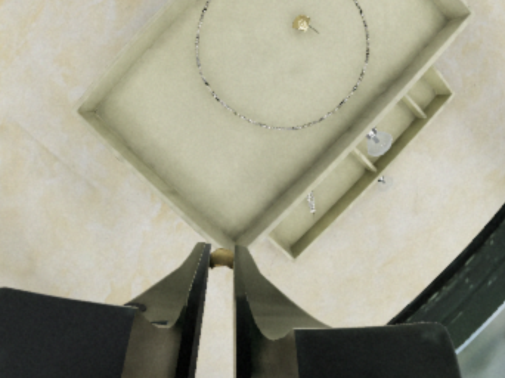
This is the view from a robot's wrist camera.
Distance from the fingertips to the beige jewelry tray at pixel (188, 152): 3.4 inches.
